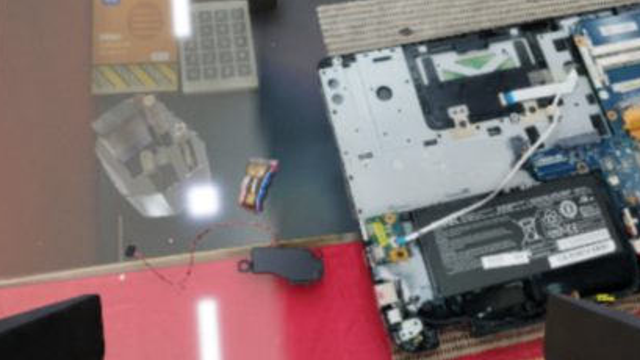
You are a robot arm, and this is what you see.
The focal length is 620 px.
Does the direction the gripper faces take it within 5 centimeters of the brown candy wrapper? (yes/no)
Answer: no
L/R offset to the spot at pixel (474, 141) from the tips?
Answer: 12.8 centimeters right
Could you work out how far sideways the hand must move to line up with the open laptop chassis at (426, 157)?
Answer: 8.6 centimeters right
How far is the open laptop chassis at (426, 157) in front of your fingers, counting only the gripper's forward direction?
Answer: 37.0 centimeters
Left or right: where is the black laptop speaker at (291, 268) relative to the jaws?
Answer: left
